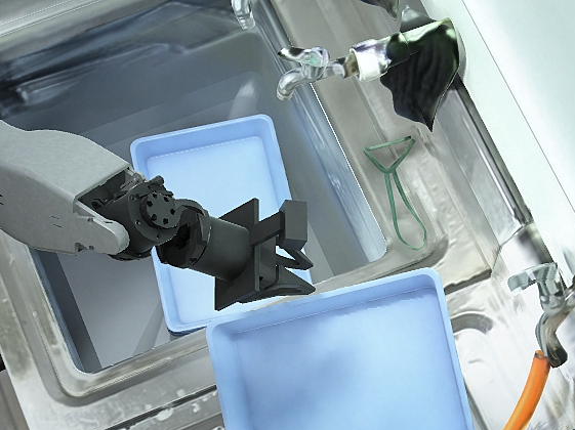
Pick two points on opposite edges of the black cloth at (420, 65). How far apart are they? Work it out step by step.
Physical span ~ 11.2 cm
Opposite edges: (400, 116), (438, 25)
Span in the image = sqrt((438 - 400)**2 + (116 - 25)**2) = 99 px
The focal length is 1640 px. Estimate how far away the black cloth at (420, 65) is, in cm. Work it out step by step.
Depth = focal length * physical span / span in the image = 1640 * 11.2 / 99 = 185.5 cm
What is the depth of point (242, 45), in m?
2.27
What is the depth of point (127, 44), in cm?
214.7
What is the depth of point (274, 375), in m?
1.83
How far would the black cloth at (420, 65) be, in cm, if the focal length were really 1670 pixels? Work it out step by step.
Depth = focal length * physical span / span in the image = 1670 * 11.2 / 99 = 188.9 cm
